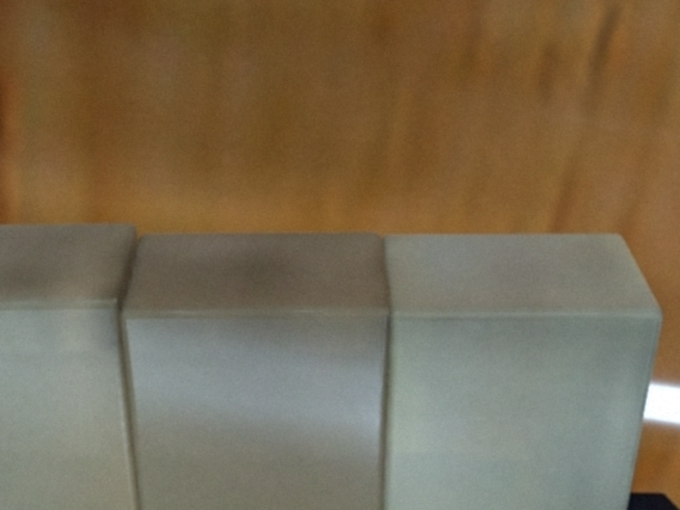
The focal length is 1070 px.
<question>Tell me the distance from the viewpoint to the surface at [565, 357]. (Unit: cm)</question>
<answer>9.7 centimetres</answer>
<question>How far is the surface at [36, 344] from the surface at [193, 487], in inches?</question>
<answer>0.8 inches</answer>
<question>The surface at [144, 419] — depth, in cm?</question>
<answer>9.9 centimetres</answer>
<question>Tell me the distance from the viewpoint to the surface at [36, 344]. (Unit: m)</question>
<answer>0.094 metres</answer>
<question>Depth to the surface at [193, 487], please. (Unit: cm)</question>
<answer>10.3 centimetres</answer>
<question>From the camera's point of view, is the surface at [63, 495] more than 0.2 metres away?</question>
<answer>nope</answer>
